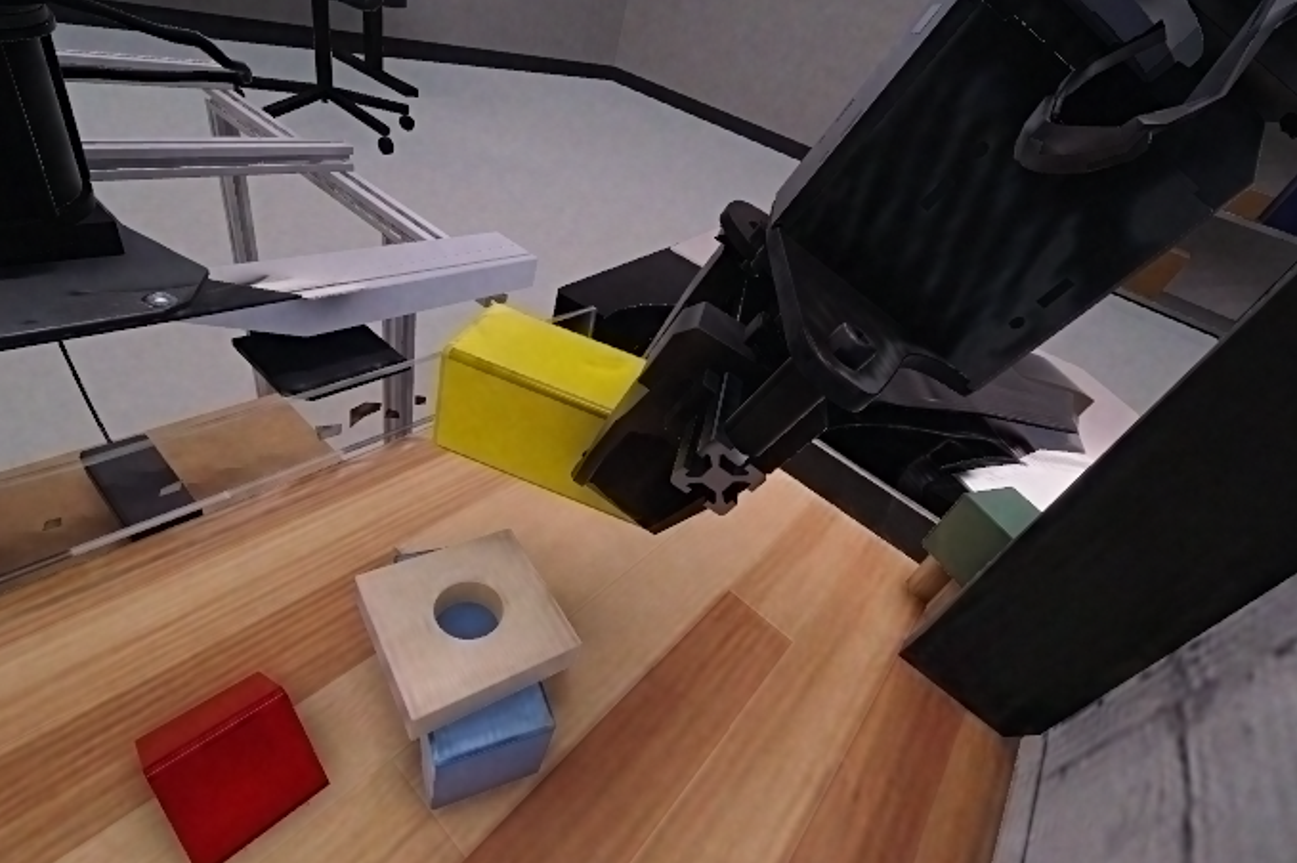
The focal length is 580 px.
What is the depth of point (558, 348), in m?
0.138
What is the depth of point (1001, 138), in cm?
7.9
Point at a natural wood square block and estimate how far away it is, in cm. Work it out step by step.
Location: (476, 674)
Opposite edges: (378, 660), (550, 593)
Size in the image = √((550 − 378)² + (660 − 593)²) = 185 px
True size ≈ 4.4 cm
Depth = focal length × true size / size in the image = 580 × 4.4 / 185 = 13.8 cm
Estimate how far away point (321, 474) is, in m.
0.221
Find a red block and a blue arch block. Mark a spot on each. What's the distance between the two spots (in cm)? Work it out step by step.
Red block: pixel (209, 795), depth ≈ 12.9 cm
Blue arch block: pixel (478, 747), depth ≈ 13.4 cm
Gap in the image plane ≈ 5.9 cm
Depth gap = 13.4 − 12.9 = 0.5 cm
Distance = √(gap in the image plane² + depth gap²) = √(5.9² + 0.5²) = 5.9 cm
